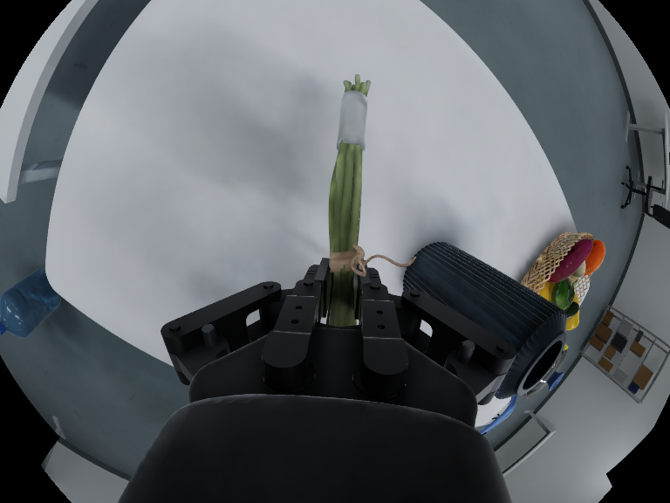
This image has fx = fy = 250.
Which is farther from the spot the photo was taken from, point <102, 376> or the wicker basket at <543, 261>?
point <102, 376>
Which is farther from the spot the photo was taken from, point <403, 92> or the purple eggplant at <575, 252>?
the purple eggplant at <575, 252>
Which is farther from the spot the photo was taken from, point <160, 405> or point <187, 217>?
point <160, 405>
